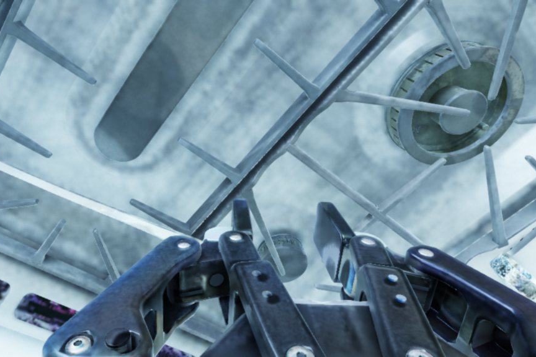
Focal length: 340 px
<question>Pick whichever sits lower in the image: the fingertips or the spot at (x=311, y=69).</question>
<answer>the fingertips</answer>
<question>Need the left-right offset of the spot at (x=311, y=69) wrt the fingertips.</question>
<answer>right 58 mm</answer>
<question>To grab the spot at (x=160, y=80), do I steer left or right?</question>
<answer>left</answer>
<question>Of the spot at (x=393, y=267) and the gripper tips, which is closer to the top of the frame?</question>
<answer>the gripper tips</answer>
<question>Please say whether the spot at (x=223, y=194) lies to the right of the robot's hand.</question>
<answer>no</answer>
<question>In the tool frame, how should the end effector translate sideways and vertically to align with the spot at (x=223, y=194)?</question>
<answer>left 30 mm, down 42 mm</answer>
